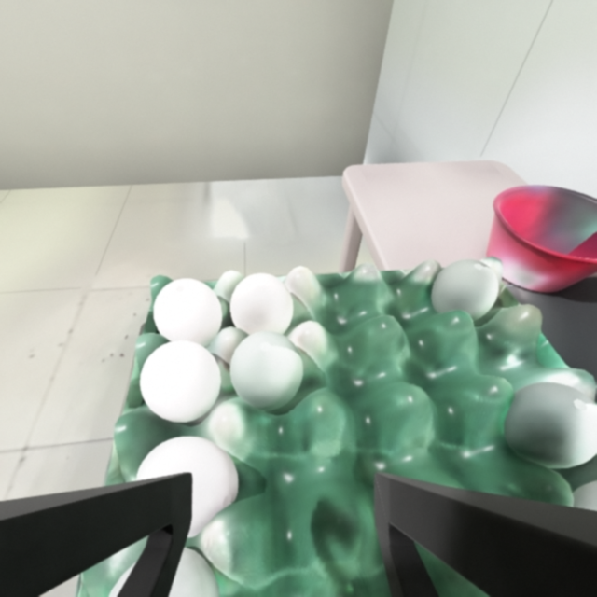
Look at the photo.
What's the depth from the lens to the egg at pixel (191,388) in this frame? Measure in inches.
about 7 inches
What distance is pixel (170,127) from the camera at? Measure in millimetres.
about 1642 millimetres
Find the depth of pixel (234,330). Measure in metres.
about 0.20 metres
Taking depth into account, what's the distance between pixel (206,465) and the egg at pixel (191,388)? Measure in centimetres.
about 4 centimetres
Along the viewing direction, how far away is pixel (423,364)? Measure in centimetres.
about 23 centimetres
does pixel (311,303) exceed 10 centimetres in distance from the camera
yes
